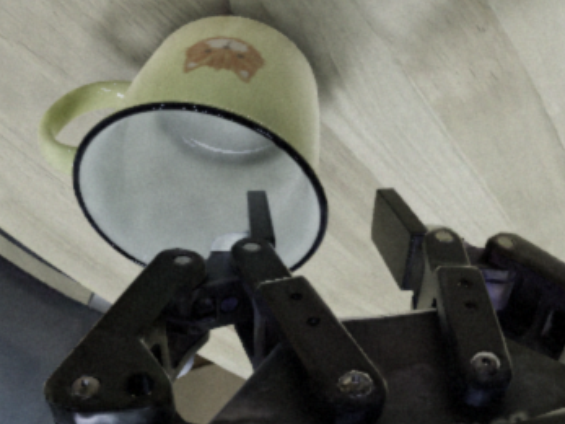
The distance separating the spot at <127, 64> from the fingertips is thirteen centimetres.
